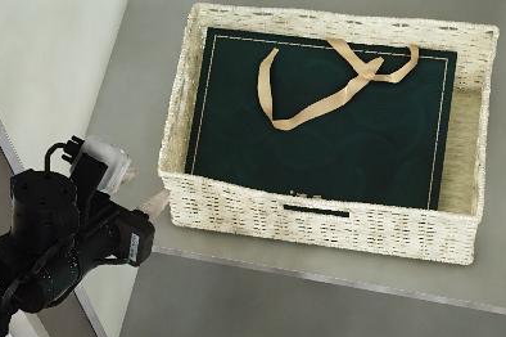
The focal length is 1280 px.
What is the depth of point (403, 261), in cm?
153.7
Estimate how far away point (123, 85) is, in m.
1.70
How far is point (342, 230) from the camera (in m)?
1.51
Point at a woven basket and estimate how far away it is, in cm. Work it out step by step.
Position in the image: (468, 187)
Edges: (168, 106), (485, 145)
Size in pixels = sqrt((485 - 168)^2 + (145 - 106)^2) = 319 px
Actual size: about 39.8 cm
Depth = focal length * actual size / size in pixels = 1280 * 39.8 / 319 = 159.7 cm
